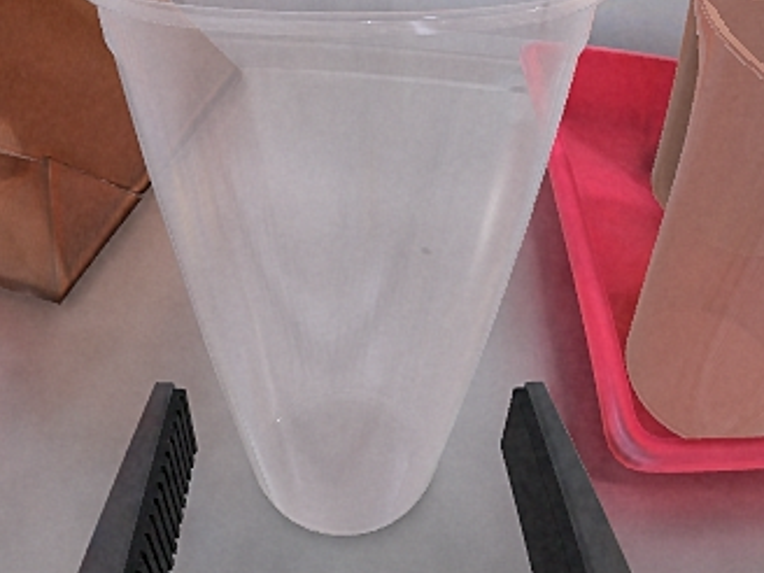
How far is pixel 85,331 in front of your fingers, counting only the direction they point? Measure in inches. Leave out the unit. 2.9
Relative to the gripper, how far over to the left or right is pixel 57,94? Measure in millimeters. left by 108
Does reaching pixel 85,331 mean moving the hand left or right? left
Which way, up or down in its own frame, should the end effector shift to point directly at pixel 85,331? down
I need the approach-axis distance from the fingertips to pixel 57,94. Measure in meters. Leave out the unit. 0.101
